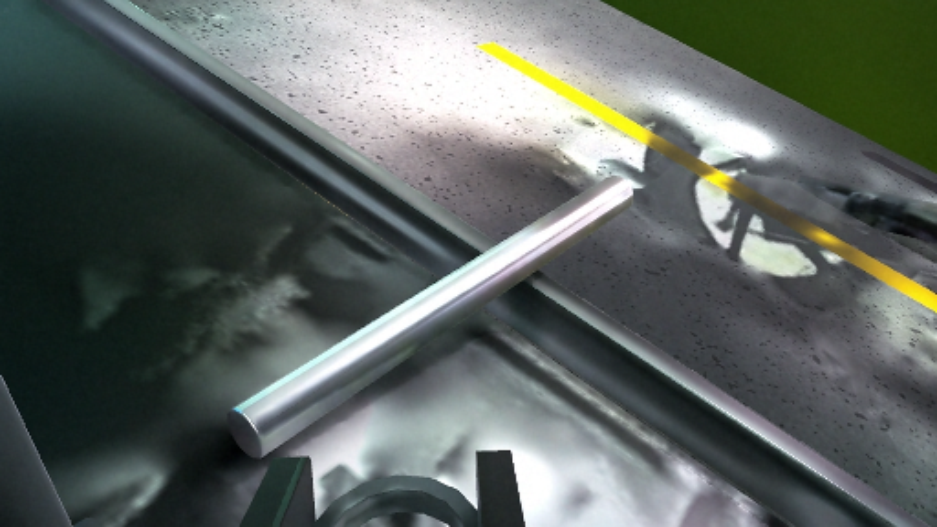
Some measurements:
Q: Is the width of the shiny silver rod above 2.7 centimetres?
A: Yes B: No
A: B
